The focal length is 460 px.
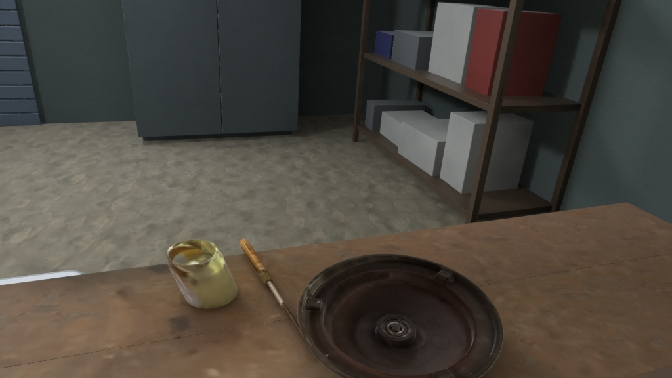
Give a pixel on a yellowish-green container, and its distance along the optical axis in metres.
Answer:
(217, 287), 0.561 metres

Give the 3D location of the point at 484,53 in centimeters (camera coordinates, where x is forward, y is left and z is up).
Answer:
(171.3, -55.5, 50.6)

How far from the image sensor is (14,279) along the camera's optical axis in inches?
38.92

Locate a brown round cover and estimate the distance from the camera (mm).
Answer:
[375,302], 572 mm

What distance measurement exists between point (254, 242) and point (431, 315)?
1.199m

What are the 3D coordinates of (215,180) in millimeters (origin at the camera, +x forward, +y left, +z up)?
(2158, 567, 42)

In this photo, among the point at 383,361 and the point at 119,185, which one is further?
the point at 119,185

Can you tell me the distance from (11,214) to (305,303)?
5.636ft

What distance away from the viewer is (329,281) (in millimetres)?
566

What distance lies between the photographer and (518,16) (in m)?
1.438

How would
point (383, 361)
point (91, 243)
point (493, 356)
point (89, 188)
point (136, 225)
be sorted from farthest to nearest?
point (89, 188) > point (136, 225) > point (91, 243) > point (383, 361) > point (493, 356)

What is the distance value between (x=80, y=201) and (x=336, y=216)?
1050 mm

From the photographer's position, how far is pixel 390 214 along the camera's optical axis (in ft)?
6.382

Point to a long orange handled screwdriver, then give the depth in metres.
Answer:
[260,273], 0.620 metres

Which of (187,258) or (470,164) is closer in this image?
(187,258)

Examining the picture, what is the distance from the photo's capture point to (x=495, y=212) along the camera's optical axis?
1.780 metres

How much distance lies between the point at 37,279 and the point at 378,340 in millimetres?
846

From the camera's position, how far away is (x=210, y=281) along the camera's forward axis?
1.813 ft

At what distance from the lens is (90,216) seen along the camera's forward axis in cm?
177.6

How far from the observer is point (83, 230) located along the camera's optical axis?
1680mm
